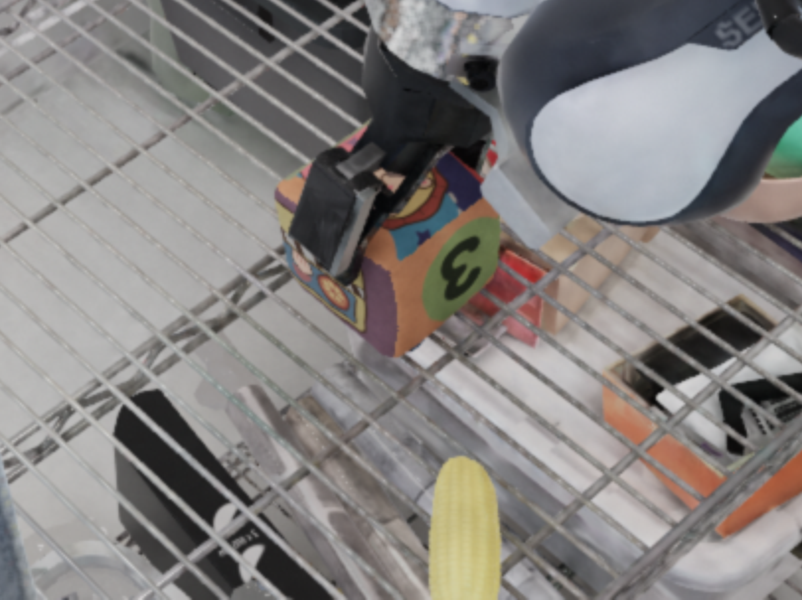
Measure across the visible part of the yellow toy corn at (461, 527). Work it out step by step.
Physical size: about 3.1 cm
Endpoints: (430, 527), (499, 527)
Size in the image = 499 - 430 = 69 px
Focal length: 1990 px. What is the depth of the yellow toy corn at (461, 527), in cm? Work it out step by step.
Distance from the camera = focal length * physical size / size in the image = 1990 * 3.1 / 69 = 89.4 cm
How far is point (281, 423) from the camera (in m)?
1.651
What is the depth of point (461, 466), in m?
0.933
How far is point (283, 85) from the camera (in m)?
1.999
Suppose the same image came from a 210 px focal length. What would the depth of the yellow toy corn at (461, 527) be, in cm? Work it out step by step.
Distance from the camera = focal length * physical size / size in the image = 210 * 3.1 / 69 = 9.4 cm
